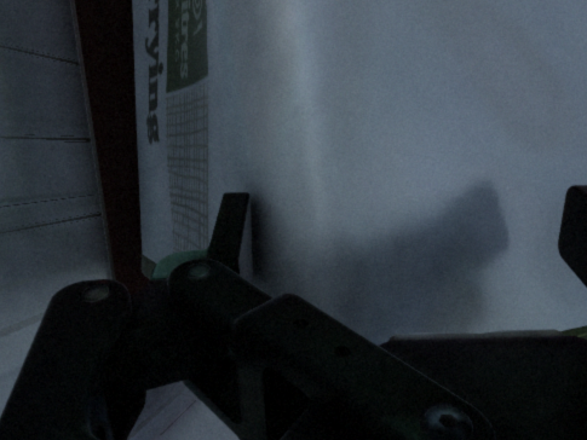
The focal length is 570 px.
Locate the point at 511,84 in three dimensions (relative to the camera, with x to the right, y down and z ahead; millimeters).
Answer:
(71, -44, 184)

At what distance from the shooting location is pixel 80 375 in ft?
0.287

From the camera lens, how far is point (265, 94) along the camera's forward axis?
0.145m

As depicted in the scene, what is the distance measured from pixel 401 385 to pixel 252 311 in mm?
28

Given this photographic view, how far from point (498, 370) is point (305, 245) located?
6.8 cm

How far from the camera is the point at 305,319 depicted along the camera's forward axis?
9.0 cm

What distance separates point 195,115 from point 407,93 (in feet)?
0.328

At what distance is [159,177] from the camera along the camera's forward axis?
0.954 feet

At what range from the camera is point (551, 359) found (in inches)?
3.55

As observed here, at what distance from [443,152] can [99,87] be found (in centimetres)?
27.1

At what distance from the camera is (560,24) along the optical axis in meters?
0.201

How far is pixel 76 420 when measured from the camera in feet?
0.262

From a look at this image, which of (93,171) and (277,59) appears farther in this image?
(93,171)

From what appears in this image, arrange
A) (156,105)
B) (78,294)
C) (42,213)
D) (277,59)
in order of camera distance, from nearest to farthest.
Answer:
(78,294)
(277,59)
(156,105)
(42,213)

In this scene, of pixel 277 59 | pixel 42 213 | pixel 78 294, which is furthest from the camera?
pixel 42 213

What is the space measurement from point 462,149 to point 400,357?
95mm

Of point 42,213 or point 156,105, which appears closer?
point 156,105

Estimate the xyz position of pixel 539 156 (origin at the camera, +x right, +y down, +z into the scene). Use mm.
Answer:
(80, -21, 185)

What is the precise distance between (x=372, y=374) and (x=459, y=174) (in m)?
0.104

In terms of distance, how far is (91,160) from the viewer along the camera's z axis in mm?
384

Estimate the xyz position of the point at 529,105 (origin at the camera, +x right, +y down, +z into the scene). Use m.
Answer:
(0.078, -0.038, 0.187)

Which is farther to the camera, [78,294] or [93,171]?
[93,171]

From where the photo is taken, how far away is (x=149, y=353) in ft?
0.357
